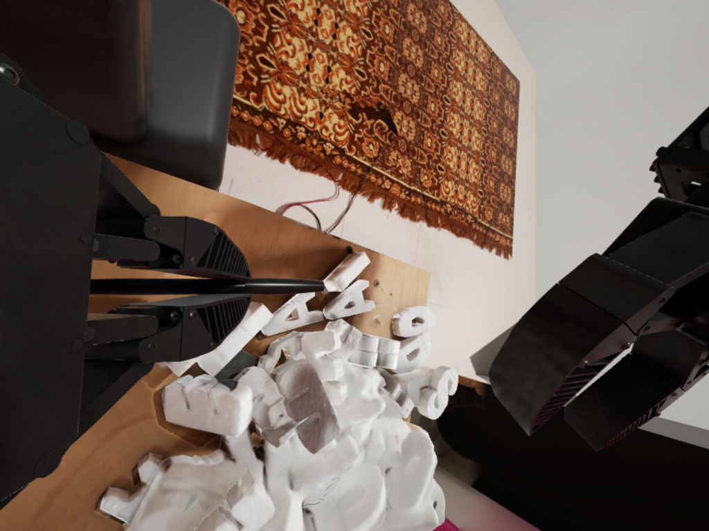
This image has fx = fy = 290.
- lens-to-black pen near column 233, row 285 distance: 0.176 m
- straight-line distance pixel column 181, row 456 to the black pen near column 233, row 285: 0.145 m
- pixel column 636, row 242 distance to camera: 0.122 m
- farther from viewpoint pixel column 126, row 72 vs the white block letter near column 277, row 323: pixel column 126, row 72
- larger camera distance pixel column 122, row 330 or pixel column 282, row 500: pixel column 282, row 500
- pixel column 181, row 456 camera distance: 0.213 m
- pixel column 72, row 348 distance to camera: 0.063 m
- pixel column 658, row 252 depth: 0.115 m
